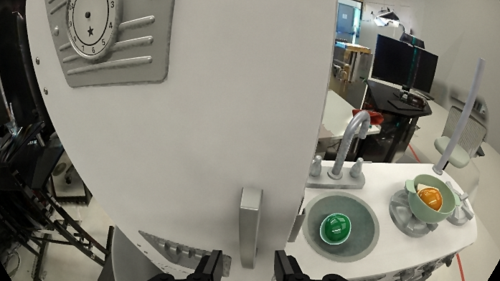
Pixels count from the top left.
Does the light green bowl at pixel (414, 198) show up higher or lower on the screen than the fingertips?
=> The light green bowl at pixel (414, 198) is higher in the picture.
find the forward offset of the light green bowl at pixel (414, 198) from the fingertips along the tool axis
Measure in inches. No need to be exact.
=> About 6 inches, forward only.
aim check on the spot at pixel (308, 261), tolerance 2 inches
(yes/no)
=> No
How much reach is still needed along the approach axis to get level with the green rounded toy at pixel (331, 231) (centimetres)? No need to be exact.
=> About 20 centimetres, forward only.
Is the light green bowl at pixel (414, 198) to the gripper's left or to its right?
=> Right!
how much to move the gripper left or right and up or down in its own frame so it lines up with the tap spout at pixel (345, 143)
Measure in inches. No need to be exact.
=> You'd move 7 inches to the right and 4 inches up.
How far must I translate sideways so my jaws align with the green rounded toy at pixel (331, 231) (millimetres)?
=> 156 millimetres to the right, roughly.
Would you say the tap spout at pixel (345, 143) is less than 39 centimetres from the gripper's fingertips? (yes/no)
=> Yes
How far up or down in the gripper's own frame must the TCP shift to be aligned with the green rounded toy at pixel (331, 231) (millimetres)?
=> The TCP, moving up or down in the tool frame to center on the green rounded toy at pixel (331, 231), needs to go 67 millimetres down.
